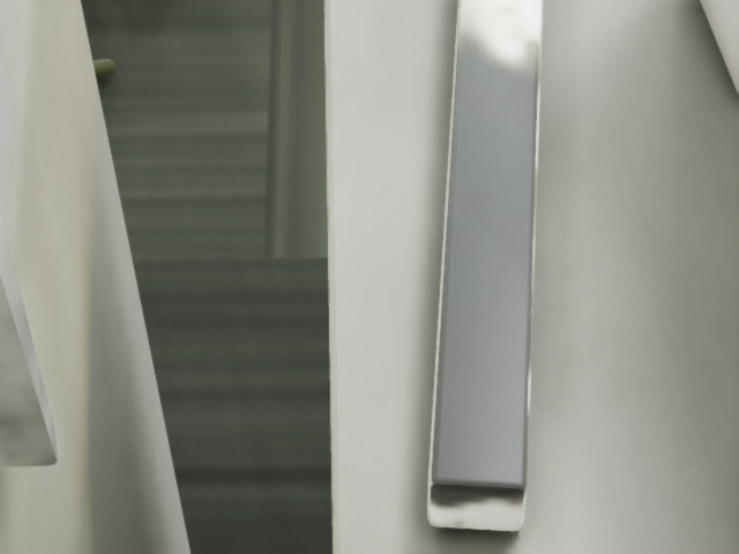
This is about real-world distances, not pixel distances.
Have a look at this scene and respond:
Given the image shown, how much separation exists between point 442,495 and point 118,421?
0.511 metres

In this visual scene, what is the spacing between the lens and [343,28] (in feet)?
2.173

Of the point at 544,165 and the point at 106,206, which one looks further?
the point at 106,206

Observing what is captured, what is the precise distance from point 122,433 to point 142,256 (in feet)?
2.730

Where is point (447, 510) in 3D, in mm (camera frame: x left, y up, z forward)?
(-21, -62, 551)

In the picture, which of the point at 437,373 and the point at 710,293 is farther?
the point at 710,293

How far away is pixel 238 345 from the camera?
5.984 ft

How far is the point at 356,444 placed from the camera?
577mm

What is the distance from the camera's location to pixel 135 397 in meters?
1.118

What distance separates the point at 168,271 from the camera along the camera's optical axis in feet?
6.121

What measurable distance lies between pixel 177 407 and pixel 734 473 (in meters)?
1.251

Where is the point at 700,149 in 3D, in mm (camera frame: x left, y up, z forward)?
(-101, 39, 633)

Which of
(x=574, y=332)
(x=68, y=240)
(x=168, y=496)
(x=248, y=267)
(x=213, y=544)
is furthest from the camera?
(x=248, y=267)

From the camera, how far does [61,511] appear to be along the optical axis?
2.716ft

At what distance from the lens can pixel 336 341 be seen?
1.957ft

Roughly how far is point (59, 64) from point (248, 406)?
95.1cm

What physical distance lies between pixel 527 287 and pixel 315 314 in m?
1.270

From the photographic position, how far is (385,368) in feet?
1.939

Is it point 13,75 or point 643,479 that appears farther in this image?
point 13,75

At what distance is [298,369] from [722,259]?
47.80 inches

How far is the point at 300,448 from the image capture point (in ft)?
5.804

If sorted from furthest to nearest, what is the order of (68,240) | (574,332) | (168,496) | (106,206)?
1. (168,496)
2. (106,206)
3. (68,240)
4. (574,332)

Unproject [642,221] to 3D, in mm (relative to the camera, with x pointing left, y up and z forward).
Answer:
(-82, 17, 619)
